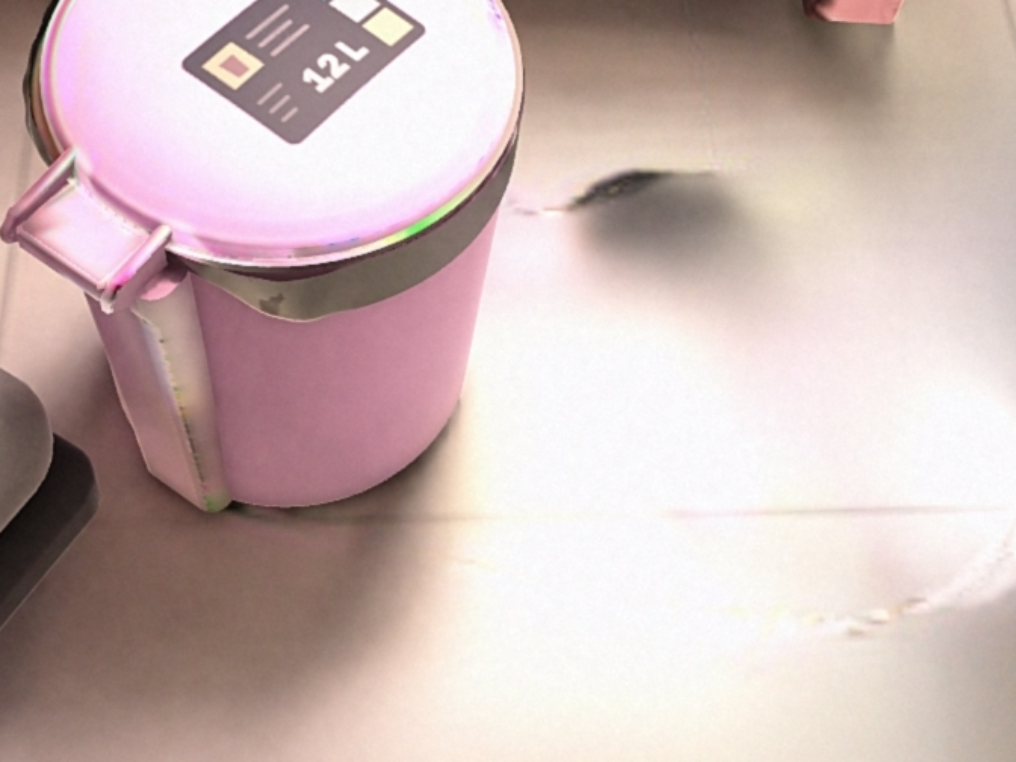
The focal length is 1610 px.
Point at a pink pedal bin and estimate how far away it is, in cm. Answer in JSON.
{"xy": [223, 235], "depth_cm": 78.4}
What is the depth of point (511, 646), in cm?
102.0
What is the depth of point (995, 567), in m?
1.107
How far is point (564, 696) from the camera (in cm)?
100.8
